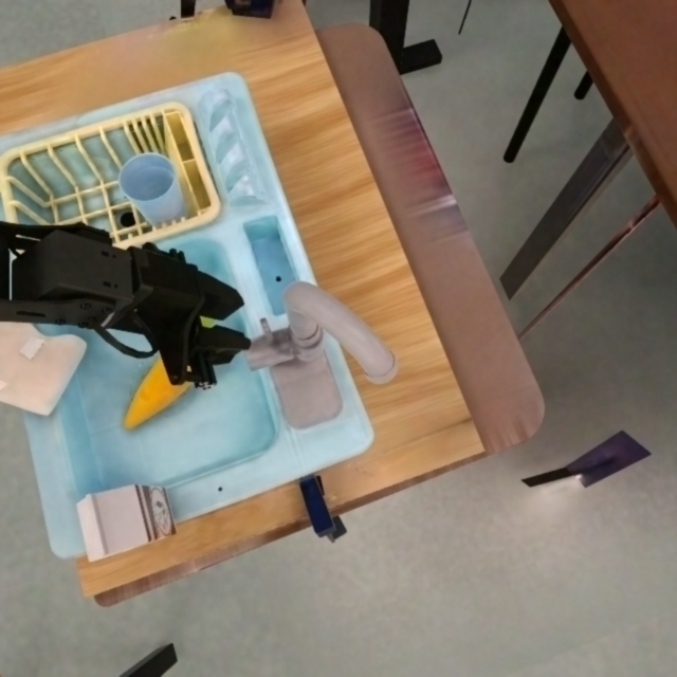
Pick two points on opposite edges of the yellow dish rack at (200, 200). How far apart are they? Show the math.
Actual size ≈ 18.5 cm
Edge pixels: (5, 217), (204, 158)
Size in the image = √((204 - 5)² + (217 - 158)²) = 208 px
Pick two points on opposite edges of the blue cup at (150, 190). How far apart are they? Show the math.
Actual size ≈ 4.4 cm
Edge pixels: (128, 198), (178, 182)
Size in the image = √((178 - 128)² + (198 - 182)²) = 52 px
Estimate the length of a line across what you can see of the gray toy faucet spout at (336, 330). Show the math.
Actual size ≈ 7.9 cm
Edge pixels: (283, 303), (396, 360)
Size in the image = √((396 - 283)² + (360 - 303)²) = 127 px
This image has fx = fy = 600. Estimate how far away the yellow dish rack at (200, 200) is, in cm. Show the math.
Depth = focal length × actual size / size in the image = 600 × 18.5 / 208 = 53.4 cm
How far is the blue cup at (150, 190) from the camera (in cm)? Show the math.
Depth = focal length × actual size / size in the image = 600 × 4.4 / 52 = 50.8 cm
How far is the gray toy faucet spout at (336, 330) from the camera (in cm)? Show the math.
Depth = focal length × actual size / size in the image = 600 × 7.9 / 127 = 37.3 cm
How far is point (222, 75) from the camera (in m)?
0.584
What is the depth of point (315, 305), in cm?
34.6
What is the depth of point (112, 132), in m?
0.567
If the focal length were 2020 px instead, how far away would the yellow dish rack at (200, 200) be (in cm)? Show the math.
Depth = focal length × actual size / size in the image = 2020 × 18.5 / 208 = 179.7 cm
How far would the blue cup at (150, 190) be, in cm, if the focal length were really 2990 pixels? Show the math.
Depth = focal length × actual size / size in the image = 2990 × 4.4 / 52 = 253.0 cm
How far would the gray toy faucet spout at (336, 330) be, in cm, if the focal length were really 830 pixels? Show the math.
Depth = focal length × actual size / size in the image = 830 × 7.9 / 127 = 51.6 cm
